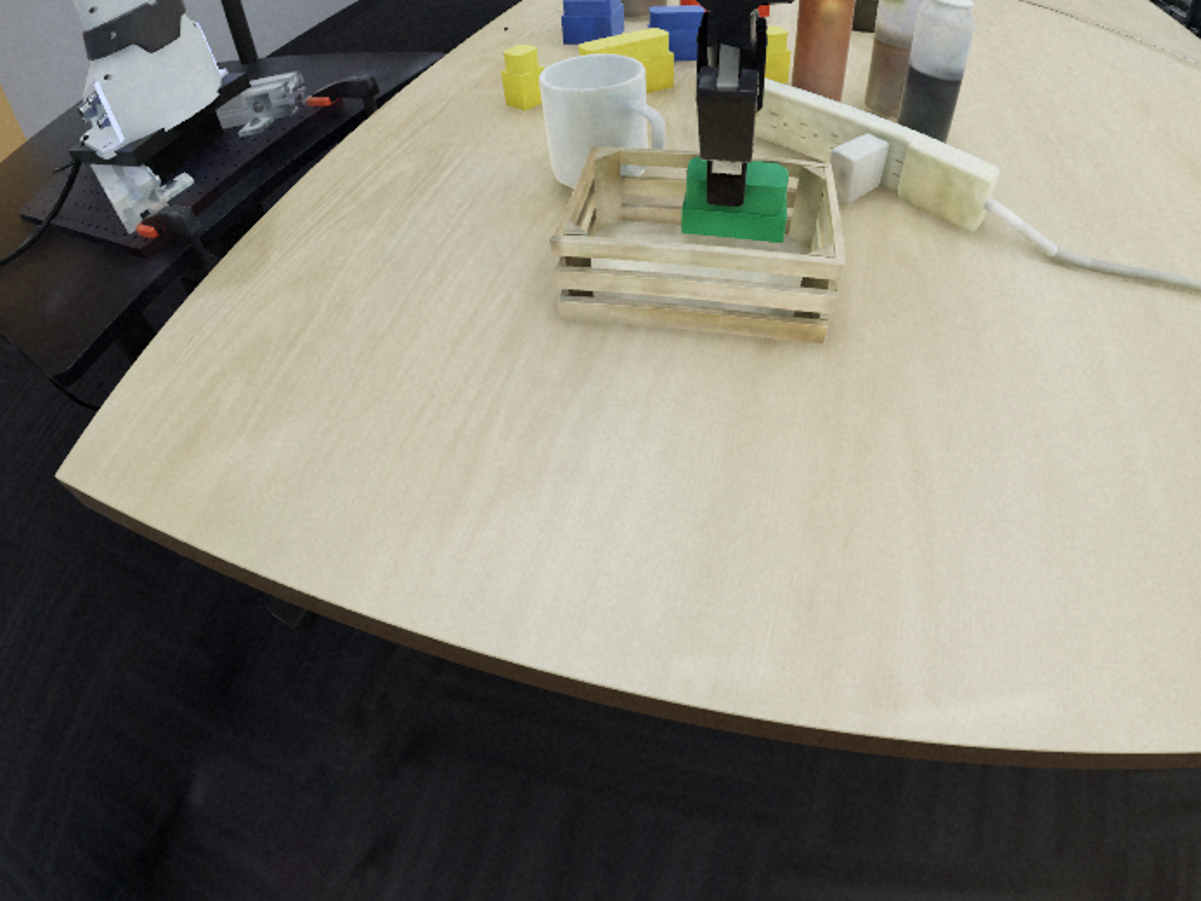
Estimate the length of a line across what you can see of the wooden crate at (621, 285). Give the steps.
Physical span ≈ 15.8 cm
Edges: (556, 228), (845, 254)
Span in pixels = sqrt((845 - 556)^2 + (254 - 228)^2) = 290 px
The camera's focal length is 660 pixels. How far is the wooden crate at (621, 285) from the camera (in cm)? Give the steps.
Distance from the camera = focal length * physical span / span in pixels = 660 * 15.8 / 290 = 36.0 cm
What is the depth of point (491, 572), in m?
0.289
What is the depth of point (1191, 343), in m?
0.377
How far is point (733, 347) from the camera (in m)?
0.374
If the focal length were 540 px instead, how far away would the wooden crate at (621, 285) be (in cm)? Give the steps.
Distance from the camera = focal length * physical span / span in pixels = 540 * 15.8 / 290 = 29.4 cm
